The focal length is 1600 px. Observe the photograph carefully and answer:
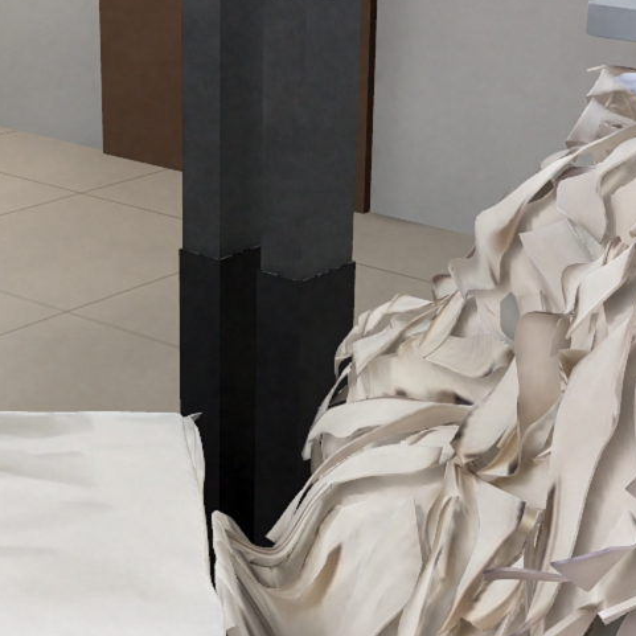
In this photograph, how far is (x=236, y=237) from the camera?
4.793 ft

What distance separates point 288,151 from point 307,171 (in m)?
0.023

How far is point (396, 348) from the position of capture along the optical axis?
3.288 ft

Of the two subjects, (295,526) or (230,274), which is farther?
(230,274)

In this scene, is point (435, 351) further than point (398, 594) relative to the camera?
Yes

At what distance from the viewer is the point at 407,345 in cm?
97.9

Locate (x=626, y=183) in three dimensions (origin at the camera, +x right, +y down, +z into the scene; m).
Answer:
(0.162, -0.071, 0.839)

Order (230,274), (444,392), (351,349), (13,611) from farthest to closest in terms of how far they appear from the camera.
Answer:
(230,274), (351,349), (444,392), (13,611)

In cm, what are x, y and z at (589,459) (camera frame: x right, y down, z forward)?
(10.9, 5.7, 64.1)

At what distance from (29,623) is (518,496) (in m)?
0.254

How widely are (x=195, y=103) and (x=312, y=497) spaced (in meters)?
0.614

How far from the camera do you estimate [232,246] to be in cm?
145.9

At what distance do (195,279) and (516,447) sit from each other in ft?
2.288

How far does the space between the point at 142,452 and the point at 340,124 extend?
506 millimetres

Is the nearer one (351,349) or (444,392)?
(444,392)

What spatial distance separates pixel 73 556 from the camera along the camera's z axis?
81.8cm

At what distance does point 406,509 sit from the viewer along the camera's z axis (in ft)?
2.781

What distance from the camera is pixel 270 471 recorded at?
147.5 cm

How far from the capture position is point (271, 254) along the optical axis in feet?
4.621

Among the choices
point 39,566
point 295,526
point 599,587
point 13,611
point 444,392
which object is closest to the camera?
point 599,587

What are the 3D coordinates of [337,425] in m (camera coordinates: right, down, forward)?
(0.012, 0.066, 0.976)

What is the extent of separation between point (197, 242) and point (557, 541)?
865mm

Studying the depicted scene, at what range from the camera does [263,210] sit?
140.1 cm
